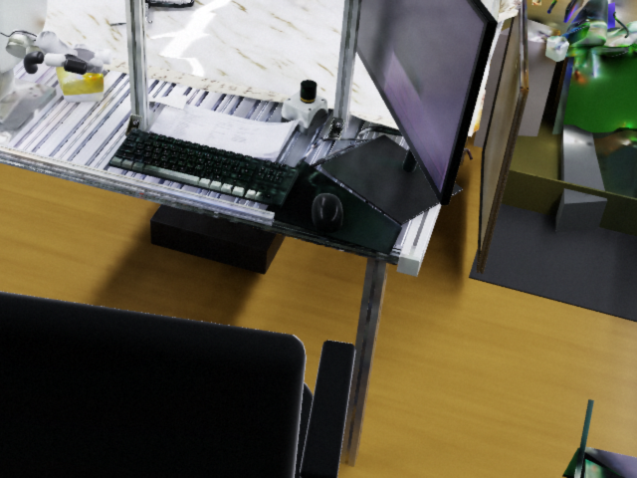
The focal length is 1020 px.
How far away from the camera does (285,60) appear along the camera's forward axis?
2433 millimetres

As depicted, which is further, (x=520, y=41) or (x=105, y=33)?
(x=520, y=41)

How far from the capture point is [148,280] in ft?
9.50

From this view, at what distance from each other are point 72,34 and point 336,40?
2.101ft

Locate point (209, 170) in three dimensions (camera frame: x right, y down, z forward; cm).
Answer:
(-21.8, -13.7, 204.1)

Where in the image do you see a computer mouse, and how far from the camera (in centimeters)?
(331, 213), 194.6 centimeters

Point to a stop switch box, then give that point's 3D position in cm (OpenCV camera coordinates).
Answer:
[301,104], at (-3.7, -29.0, 218.8)

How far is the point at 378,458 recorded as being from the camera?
2477 millimetres

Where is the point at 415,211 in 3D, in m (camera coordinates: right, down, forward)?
(0.192, -0.054, 2.016)

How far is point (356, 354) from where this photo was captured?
2.21 m

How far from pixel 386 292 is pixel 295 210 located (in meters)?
0.99

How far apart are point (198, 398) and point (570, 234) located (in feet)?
7.00

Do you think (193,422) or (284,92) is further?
(284,92)

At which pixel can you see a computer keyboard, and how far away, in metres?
[227, 181], 2.020 metres

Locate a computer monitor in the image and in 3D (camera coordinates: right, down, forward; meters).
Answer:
[403,42], at (0.159, -0.367, 1.901)

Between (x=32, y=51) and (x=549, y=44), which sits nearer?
(x=32, y=51)

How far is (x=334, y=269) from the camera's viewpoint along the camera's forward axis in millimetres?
2990

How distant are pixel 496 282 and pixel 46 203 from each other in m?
1.38

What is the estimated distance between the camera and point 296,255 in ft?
9.92

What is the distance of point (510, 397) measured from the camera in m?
2.66

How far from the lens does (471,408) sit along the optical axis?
262.0cm
